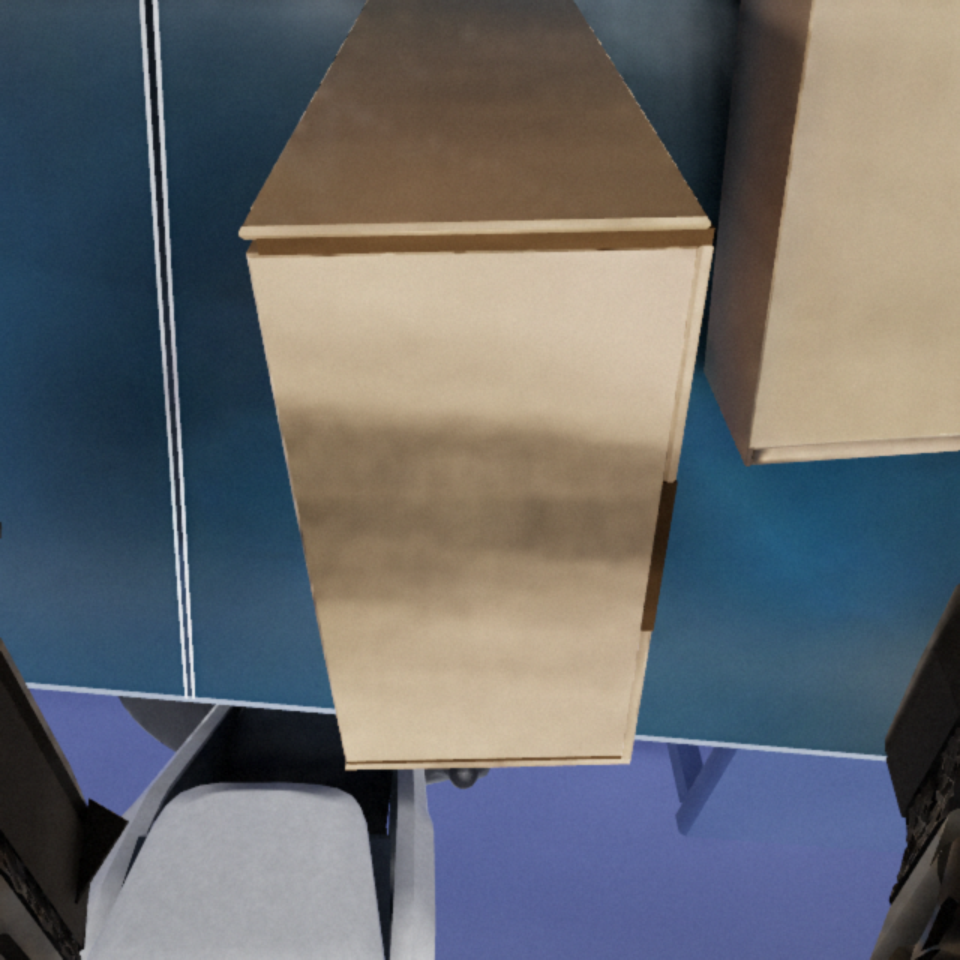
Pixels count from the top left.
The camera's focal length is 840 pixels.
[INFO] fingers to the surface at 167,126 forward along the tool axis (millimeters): 182
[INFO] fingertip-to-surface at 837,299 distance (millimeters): 159
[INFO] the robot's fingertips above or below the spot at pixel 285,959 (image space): above
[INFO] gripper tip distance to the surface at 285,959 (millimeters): 440
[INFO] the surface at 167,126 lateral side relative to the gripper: left
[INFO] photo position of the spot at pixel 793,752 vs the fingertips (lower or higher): lower
